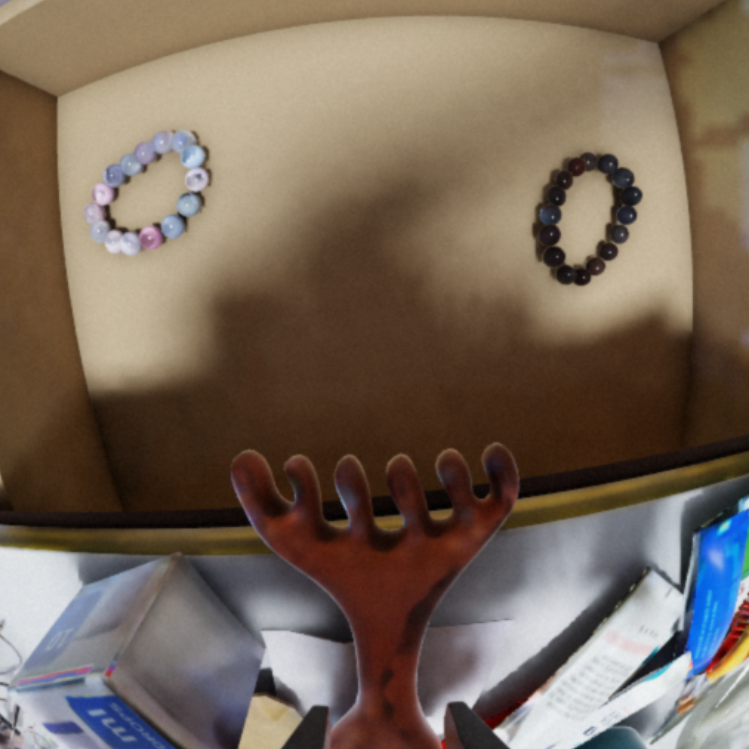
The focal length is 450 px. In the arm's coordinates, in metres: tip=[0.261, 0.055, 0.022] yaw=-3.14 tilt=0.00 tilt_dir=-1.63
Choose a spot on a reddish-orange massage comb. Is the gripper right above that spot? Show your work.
Reddish-orange massage comb: at (393, 615)
Spot straight below the gripper: (385, 659)
Error right in the picture ≈ 0.002 m
Error up in the picture ≈ 0.016 m
Picture right, in the arm's axes = (cos(yaw), sin(yaw)) = (cos(-3.14), sin(-3.14)) = (-1.000, -0.002)
Picture up, in the arm's axes = (-sin(yaw), cos(yaw)) = (0.002, -1.000)
Move = error right × picture right + error up × picture up = 0.002 × (-1.000, -0.002) + 0.016 × (0.002, -1.000) = (-0.002, -0.016) m
New position = tip + move = (0.261, 0.055) + (-0.002, -0.016) = (0.259, 0.039) m
Distance to move = √((-0.002)² + (-0.016)²) = 0.016 m
Lined up (within 0.02 m)? 0.016 < 0.02, so yes
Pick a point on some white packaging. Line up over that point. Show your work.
White packaging: at (610, 650)
Spot straight below the gripper: (385, 659)
Error right in the picture ≈ 0.079 m
Error up in the picture ≈ -0.017 m (as if seen from straight overhead; perspective puts the point's pixel above the landing spot)
Picture right, in the arm's axes = (cos(yaw), sin(yaw)) = (cos(-3.14), sin(-3.14)) = (-1.000, -0.002)
Picture up, in the arm's axes = (-sin(yaw), cos(yaw)) = (0.002, -1.000)
Move = error right × picture right + error up × picture up = 0.079 × (-1.000, -0.002) + (-0.017) × (0.002, -1.000) = (-0.079, 0.017) m
New position = tip + move = (0.261, 0.055) + (-0.079, 0.017) = (0.182, 0.072) m
Distance to move = √((-0.079)² + 0.017²) = 0.081 m
Already lined up (within 0.02 m)? 0.081 ≥ 0.02, so no
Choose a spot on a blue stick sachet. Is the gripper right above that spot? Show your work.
Blue stick sachet: at (720, 598)
Spot straight below the gripper: (385, 659)
Error right in the picture ≈ 0.120 m
Error up in the picture ≈ 0.001 m
Picture right, in the arm's axes = (cos(yaw), sin(yaw)) = (cos(-3.14), sin(-3.14)) = (-1.000, -0.002)
Picture up, in the arm's axes = (-sin(yaw), cos(yaw)) = (0.002, -1.000)
Move = error right × picture right + error up × picture up = 0.120 × (-1.000, -0.002) + 0.001 × (0.002, -1.000) = (-0.120, -0.001) m
New position = tip + move = (0.261, 0.055) + (-0.120, -0.001) = (0.141, 0.054) m
Distance to move = √((-0.120)² + (-0.001)²) = 0.120 m
Lined up (within 0.02 m)? 0.120 ≥ 0.02, so no
